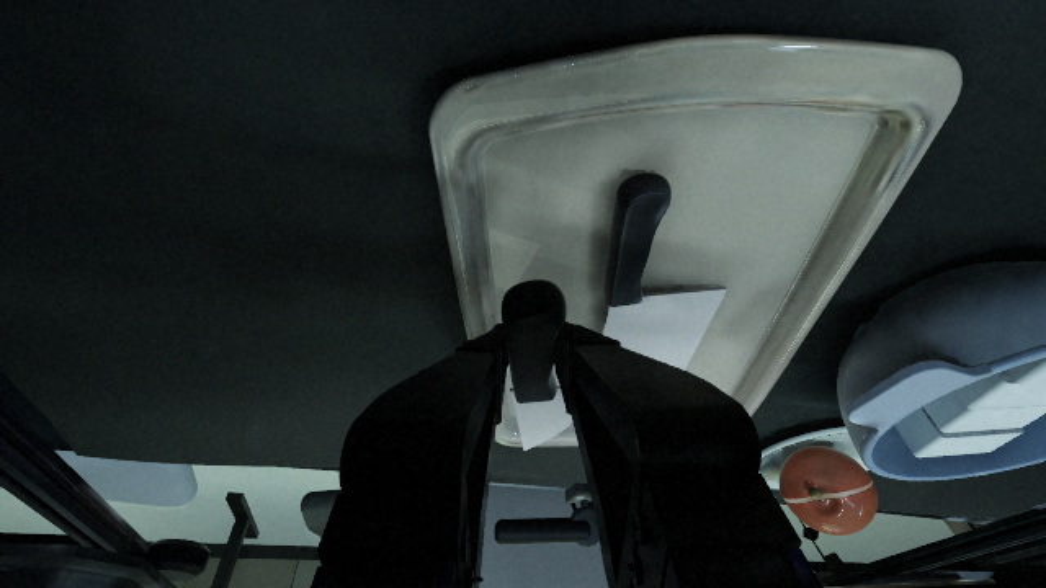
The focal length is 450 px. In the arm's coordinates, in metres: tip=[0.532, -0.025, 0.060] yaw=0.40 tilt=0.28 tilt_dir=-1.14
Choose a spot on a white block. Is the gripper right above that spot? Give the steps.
White block: at (940, 410)
Where the gripper would land: (523, 256)
Error right in the image ≈ 0.184 m
Error up in the image ≈ -0.066 m
Image right, in the arm's axes = (cos(yaw), sin(yaw)) = (cos(0.40), sin(0.40)) = (0.921, 0.389)
Image up, in the arm's axes = (-sin(yaw), cos(yaw)) = (-0.389, 0.921)
Move = error right × image right + error up × image up = 0.184 × (0.921, 0.389) + (-0.066) × (-0.389, 0.921) = (0.195, 0.011) m
New position = tip + move = (0.532, -0.025) + (0.195, 0.011) = (0.727, -0.014) m
Length of the move = √(0.195² + 0.011²) = 0.195 m
Lined up (within 0.02 m)? 0.195 ≥ 0.02, so no
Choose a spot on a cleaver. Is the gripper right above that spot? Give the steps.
Cleaver: at (669, 317)
Where the gripper would land: (523, 256)
Error right in the image ≈ 0.063 m
Error up in the image ≈ -0.033 m
Image right, in the arm's axes = (cos(yaw), sin(yaw)) = (cos(0.40), sin(0.40)) = (0.921, 0.389)
Image up, in the arm's axes = (-sin(yaw), cos(yaw)) = (-0.389, 0.921)
Move = error right × image right + error up × image up = 0.063 × (0.921, 0.389) + (-0.033) × (-0.389, 0.921) = (0.071, -0.006) m
New position = tip + move = (0.532, -0.025) + (0.071, -0.006) = (0.603, -0.031) m
Length of the move = √(0.071² + (-0.006)²) = 0.071 m
Lined up (within 0.02 m)? 0.071 ≥ 0.02, so no
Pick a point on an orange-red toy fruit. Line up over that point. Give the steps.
Orange-red toy fruit: at (818, 477)
Where the gripper would land: (523, 256)
Error right in the image ≈ 0.185 m
Error up in the image ≈ -0.173 m
Image right, in the arm's axes = (cos(yaw), sin(yaw)) = (cos(0.40), sin(0.40)) = (0.921, 0.389)
Image up, in the arm's axes = (-sin(yaw), cos(yaw)) = (-0.389, 0.921)
Move = error right × image right + error up × image up = 0.185 × (0.921, 0.389) + (-0.173) × (-0.389, 0.921) = (0.238, -0.087) m
New position = tip + move = (0.532, -0.025) + (0.238, -0.087) = (0.770, -0.112) m
Length of the move = √(0.238² + (-0.087)²) = 0.253 m
Already lined up (within 0.02 m)? 0.253 ≥ 0.02, so no
